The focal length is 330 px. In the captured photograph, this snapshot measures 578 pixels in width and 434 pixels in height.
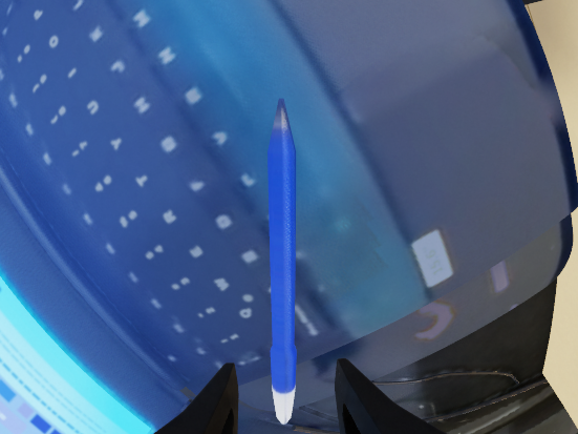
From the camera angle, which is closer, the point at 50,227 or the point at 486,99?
the point at 486,99

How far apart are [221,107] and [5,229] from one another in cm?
12.6

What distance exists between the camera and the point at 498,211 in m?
0.121

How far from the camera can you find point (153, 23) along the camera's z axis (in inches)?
3.80

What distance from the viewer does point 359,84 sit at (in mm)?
105

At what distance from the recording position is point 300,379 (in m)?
0.179

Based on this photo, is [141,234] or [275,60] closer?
[275,60]

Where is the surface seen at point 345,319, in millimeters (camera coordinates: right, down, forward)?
(25, 46, 141)

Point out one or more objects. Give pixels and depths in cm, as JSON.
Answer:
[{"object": "blue pen", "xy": [280, 218], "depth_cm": 11.3}]

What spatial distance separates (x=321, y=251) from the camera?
129 mm

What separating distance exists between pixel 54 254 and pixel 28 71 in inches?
3.30

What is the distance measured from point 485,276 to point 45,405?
23.7 cm

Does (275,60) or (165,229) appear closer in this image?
(275,60)

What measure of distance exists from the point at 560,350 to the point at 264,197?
248 millimetres

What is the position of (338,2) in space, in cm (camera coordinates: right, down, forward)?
(1.7, -7.2, 9.4)

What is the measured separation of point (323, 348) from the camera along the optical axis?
0.148m

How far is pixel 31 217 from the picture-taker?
0.120 m

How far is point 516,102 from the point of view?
0.104m
